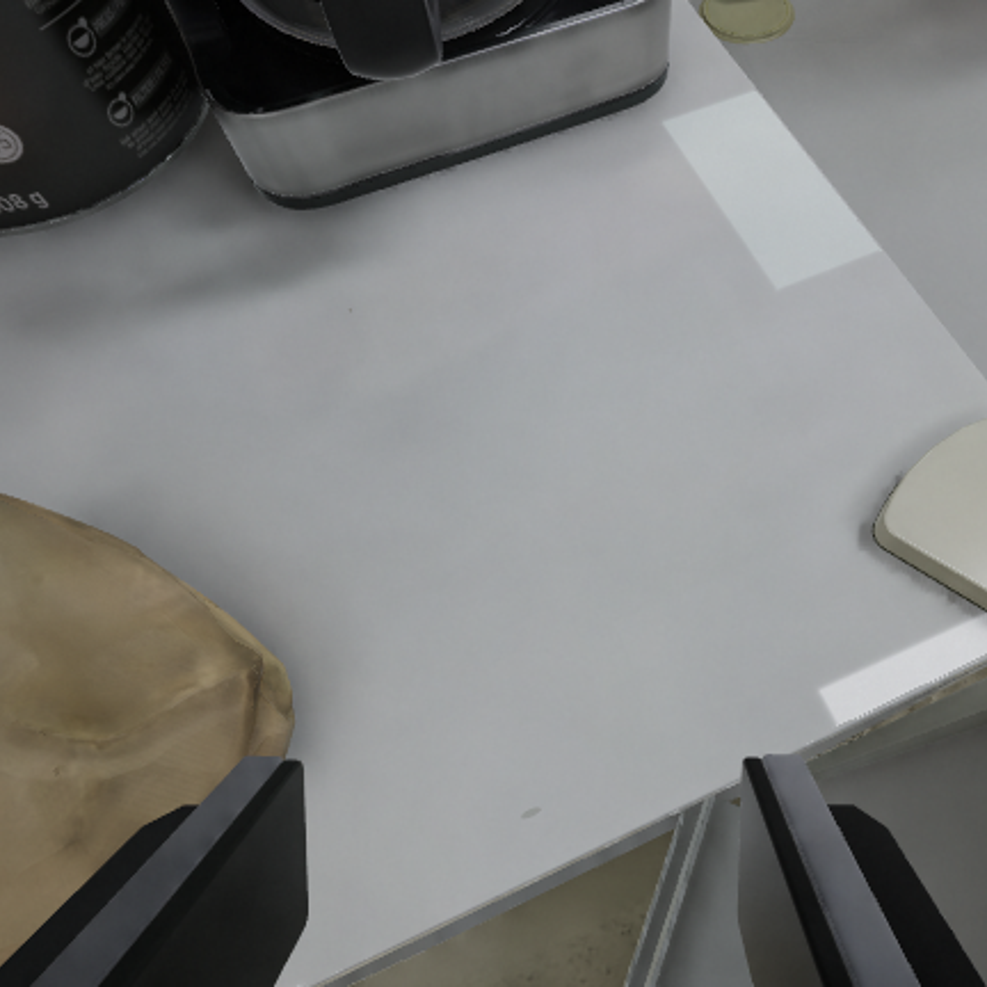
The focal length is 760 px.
The surface at <115, 732> is located 153 mm from the end effector's fingertips.
The surface at <321, 135> is located 297 mm from the end effector's fingertips.
